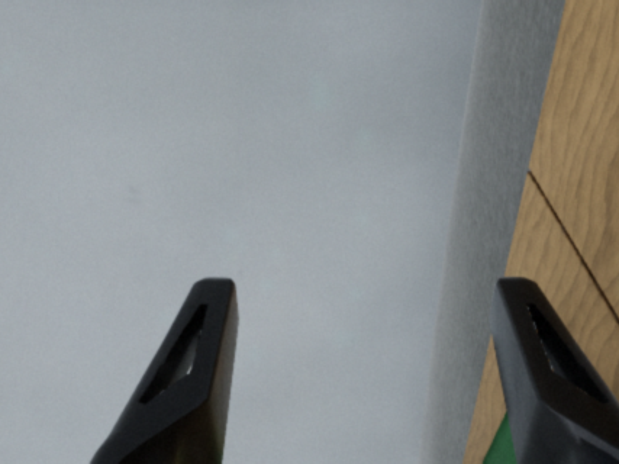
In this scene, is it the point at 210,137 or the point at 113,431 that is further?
the point at 210,137

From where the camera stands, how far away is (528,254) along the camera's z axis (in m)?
0.239

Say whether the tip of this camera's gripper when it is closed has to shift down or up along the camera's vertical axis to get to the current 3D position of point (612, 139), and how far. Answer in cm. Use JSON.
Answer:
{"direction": "up", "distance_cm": 3.1}

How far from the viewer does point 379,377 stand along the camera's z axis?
0.830 metres

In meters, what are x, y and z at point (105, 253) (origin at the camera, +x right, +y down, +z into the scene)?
(-0.192, 0.020, 0.672)

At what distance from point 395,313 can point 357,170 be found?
0.646ft

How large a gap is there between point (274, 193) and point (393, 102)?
0.448 ft

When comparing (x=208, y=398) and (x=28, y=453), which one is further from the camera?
(x=28, y=453)

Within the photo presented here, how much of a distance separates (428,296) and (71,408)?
0.421 metres

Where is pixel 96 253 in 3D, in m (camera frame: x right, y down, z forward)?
(-0.200, 0.020, 0.671)

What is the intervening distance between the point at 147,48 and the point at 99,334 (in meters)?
0.325

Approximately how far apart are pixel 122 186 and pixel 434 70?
28.7 centimetres

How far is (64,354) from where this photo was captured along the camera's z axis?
753 millimetres

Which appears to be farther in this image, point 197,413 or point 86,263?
point 86,263

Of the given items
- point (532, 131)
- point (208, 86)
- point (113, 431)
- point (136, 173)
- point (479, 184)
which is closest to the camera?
point (113, 431)

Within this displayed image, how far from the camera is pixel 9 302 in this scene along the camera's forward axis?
0.700 metres

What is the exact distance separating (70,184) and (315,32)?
25.1cm

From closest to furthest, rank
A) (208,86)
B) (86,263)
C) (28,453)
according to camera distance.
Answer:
(208,86) → (86,263) → (28,453)

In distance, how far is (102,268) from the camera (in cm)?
68.4

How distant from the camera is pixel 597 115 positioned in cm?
18.3

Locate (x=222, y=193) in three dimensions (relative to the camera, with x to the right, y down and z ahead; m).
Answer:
(-0.079, -0.035, 0.642)

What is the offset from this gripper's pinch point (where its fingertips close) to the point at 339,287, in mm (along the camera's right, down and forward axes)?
(23, 50, 629)

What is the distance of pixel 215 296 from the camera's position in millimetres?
101

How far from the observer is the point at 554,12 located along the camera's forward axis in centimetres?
24.9

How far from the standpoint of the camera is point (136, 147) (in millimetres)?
604

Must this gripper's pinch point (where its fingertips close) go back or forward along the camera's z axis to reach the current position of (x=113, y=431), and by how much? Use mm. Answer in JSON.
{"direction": "back", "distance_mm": 23}

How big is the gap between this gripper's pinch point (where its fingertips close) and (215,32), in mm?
479
